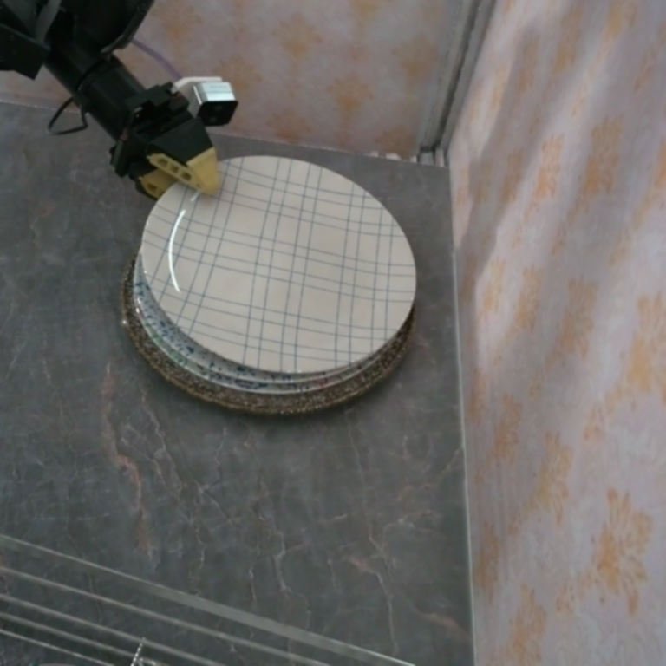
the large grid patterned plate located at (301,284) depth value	661mm
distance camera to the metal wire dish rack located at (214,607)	399mm
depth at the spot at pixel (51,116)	844mm
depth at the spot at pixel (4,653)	473mm
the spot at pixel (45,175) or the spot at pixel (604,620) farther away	the spot at pixel (45,175)
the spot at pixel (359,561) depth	542mm
